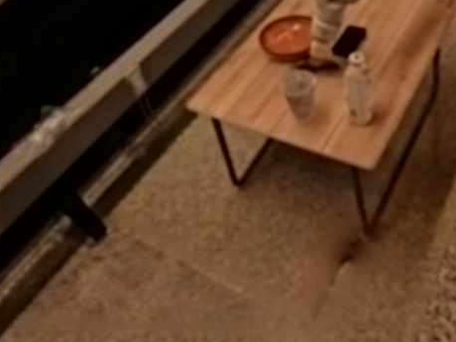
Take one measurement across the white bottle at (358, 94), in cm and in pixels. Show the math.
Real size ≈ 6.9 cm
Opposite edges: (345, 95), (372, 94)
Apparent size = √((372 − 345)² + (95 − 94)²) = 27 px
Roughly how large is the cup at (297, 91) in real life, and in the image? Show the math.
Real size ≈ 13.8 cm
Opposite edges: (297, 70), (297, 120)
Apparent size = 120 − 70 = 50 px
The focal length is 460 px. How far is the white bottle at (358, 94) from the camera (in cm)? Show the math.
Depth = focal length × real size ÷ apparent size = 460 × 6.9 ÷ 27 = 117.6 cm
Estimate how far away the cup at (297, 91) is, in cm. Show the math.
Depth = focal length × real size ÷ apparent size = 460 × 13.8 ÷ 50 = 127.0 cm
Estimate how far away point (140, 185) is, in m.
1.809
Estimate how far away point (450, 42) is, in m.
2.093
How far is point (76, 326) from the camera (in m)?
1.453
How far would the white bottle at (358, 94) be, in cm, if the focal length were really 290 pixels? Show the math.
Depth = focal length × real size ÷ apparent size = 290 × 6.9 ÷ 27 = 74.1 cm
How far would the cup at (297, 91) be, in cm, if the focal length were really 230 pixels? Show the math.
Depth = focal length × real size ÷ apparent size = 230 × 13.8 ÷ 50 = 63.5 cm
